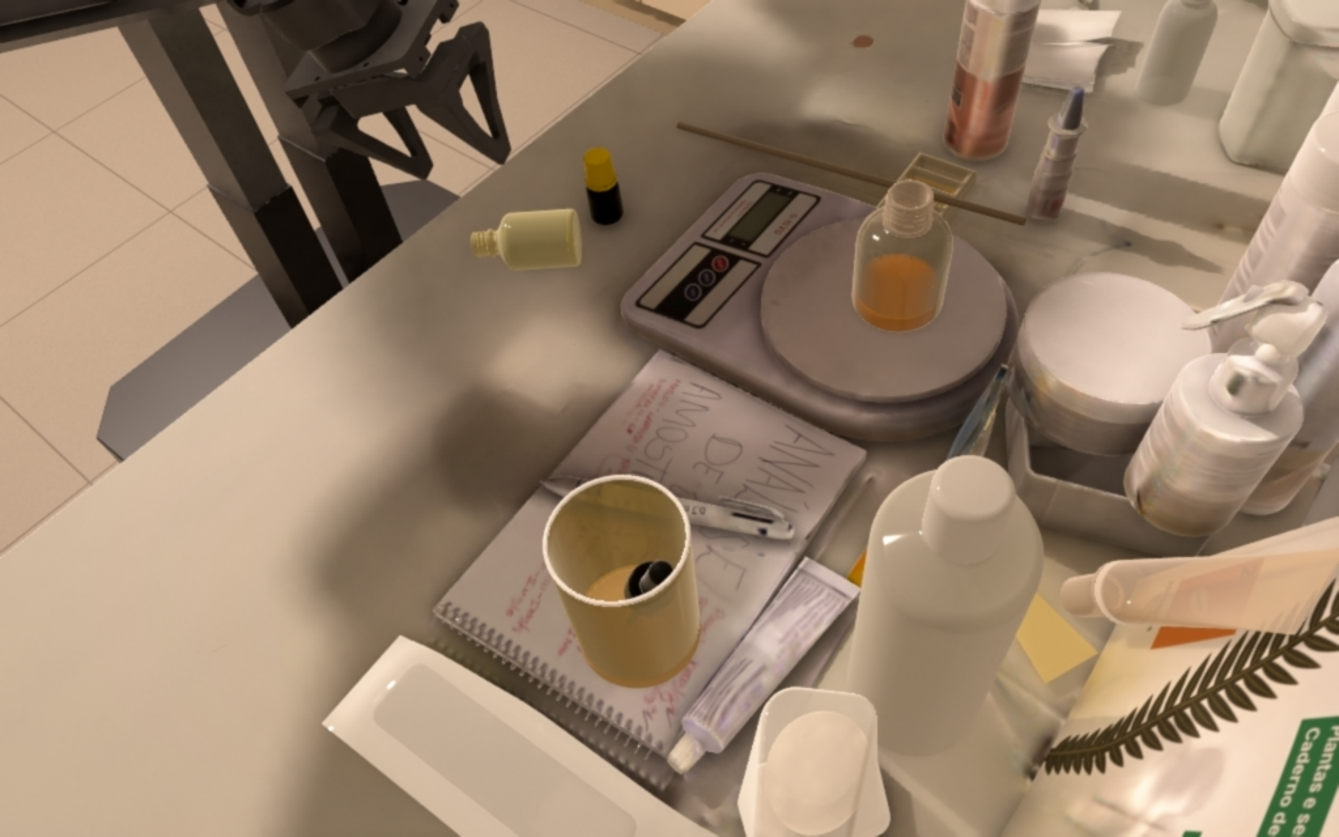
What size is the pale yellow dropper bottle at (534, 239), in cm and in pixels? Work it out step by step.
Physical size ≈ 7.6 cm
Opposite edges: (472, 244), (580, 237)
Size in the image = √((580 - 472)² + (244 - 237)²) = 108 px
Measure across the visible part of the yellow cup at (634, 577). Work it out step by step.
Physical size ≈ 6.4 cm
Opposite edges: (563, 607), (692, 554)
Size in the image = √((692 - 563)² + (607 - 554)²) = 139 px
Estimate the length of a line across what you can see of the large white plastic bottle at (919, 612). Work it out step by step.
Physical size ≈ 6.1 cm
Opposite edges: (860, 593), (1011, 642)
Size in the image = √((1011 - 860)² + (642 - 593)²) = 159 px
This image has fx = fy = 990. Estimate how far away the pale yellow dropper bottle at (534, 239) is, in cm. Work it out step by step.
Depth = focal length · physical size / size in the image = 990 · 7.6 / 108 = 69.7 cm
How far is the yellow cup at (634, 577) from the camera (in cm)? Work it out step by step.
Depth = focal length · physical size / size in the image = 990 · 6.4 / 139 = 45.6 cm
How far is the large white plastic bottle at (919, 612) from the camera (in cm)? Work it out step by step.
Depth = focal length · physical size / size in the image = 990 · 6.1 / 159 = 38.0 cm
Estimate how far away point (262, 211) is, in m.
1.005
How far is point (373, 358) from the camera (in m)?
0.670
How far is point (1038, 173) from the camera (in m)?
0.667
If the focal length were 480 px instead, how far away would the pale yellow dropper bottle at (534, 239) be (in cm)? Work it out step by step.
Depth = focal length · physical size / size in the image = 480 · 7.6 / 108 = 33.8 cm
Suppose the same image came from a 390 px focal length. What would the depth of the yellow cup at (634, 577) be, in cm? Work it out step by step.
Depth = focal length · physical size / size in the image = 390 · 6.4 / 139 = 18.0 cm
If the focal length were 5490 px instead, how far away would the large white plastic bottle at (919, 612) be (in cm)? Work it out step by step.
Depth = focal length · physical size / size in the image = 5490 · 6.1 / 159 = 210.6 cm
